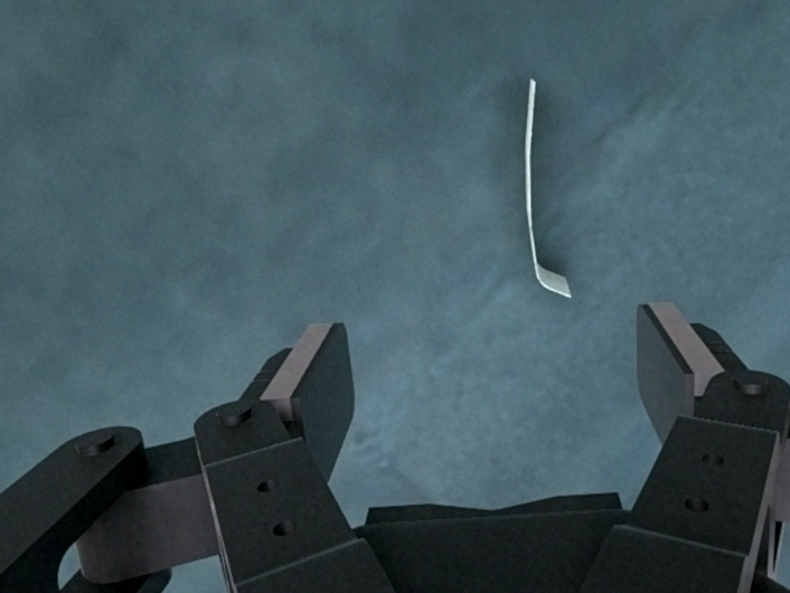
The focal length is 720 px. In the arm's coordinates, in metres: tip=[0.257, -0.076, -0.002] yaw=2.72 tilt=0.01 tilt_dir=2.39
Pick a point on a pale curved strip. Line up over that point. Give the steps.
Pale curved strip: pixel (561, 283)
Going straight down, the gripper lands at: (489, 251)
Gap right in the image ≈ 0.022 m
Gap up in the image ≈ -0.009 m
Image right, in the arm's axes = (cos(yaw), sin(yaw)) = (cos(2.72), sin(2.72)) = (-0.912, 0.409)
Image up, in the arm's axes = (-sin(yaw), cos(yaw)) = (-0.409, -0.912)
Move = gap right × image right + gap up × image up = 0.022 × (-0.912, 0.409) + (-0.009) × (-0.409, -0.912) = (-0.016, 0.017) m
Goal = tip + move = (0.257, -0.076) + (-0.016, 0.017) = (0.241, -0.059) m
Length of the move = √((-0.016)² + 0.017²) = 0.023 m
Lined up to begin with (within 0.02 m)? 0.023 ≥ 0.02, so no
